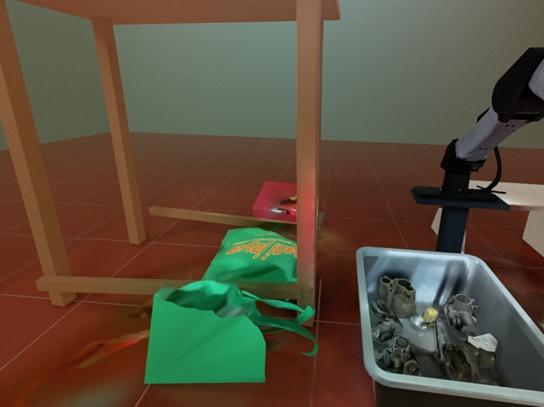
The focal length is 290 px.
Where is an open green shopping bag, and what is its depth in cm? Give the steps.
Pixel: (196, 320)
Edges: (150, 332), (307, 330)
Size in pixels = sqrt((307 - 150)^2 + (332 - 330)^2) = 157 px
True size ≈ 26.7 cm
Distance = focal length * true size / size in pixels = 290 * 26.7 / 157 = 49.3 cm
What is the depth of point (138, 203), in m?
1.01
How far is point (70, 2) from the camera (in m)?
0.70
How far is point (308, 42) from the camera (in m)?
0.51
